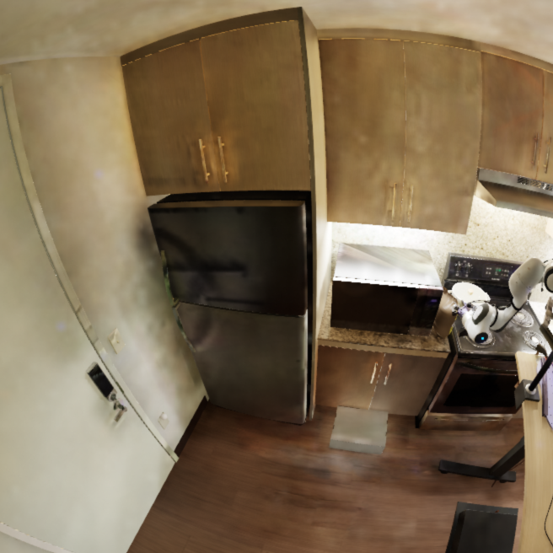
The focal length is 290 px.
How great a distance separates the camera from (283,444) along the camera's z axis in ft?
6.22

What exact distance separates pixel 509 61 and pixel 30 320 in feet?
7.74

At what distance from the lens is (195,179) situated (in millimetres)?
1261

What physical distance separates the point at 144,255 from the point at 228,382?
100.3 cm

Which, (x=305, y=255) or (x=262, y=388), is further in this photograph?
(x=262, y=388)

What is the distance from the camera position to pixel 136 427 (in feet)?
4.54

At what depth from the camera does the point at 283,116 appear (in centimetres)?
102.0

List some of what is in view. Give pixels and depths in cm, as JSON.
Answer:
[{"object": "freezer door", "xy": [257, 255], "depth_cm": 127.2}, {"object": "fridge door", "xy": [251, 354], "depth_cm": 163.8}, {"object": "low cabinet door", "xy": [402, 384], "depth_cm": 172.7}, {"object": "countertop microwave", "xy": [395, 305], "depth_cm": 151.0}]

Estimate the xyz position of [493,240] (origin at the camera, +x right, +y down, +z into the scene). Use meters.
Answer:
(1.473, -0.251, 1.612)

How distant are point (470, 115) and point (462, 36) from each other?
39.8cm

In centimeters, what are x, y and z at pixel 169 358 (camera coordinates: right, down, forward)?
(-67.2, 51.5, 171.2)

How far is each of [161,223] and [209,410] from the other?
5.236 ft

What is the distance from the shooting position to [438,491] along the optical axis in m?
1.41

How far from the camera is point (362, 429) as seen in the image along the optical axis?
1.81m

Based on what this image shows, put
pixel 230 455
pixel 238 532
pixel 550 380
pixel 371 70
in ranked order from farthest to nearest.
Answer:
pixel 230 455, pixel 238 532, pixel 371 70, pixel 550 380

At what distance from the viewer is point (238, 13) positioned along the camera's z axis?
779mm

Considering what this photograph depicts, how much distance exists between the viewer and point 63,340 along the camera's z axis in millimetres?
946

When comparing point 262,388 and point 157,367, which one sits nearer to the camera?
point 157,367
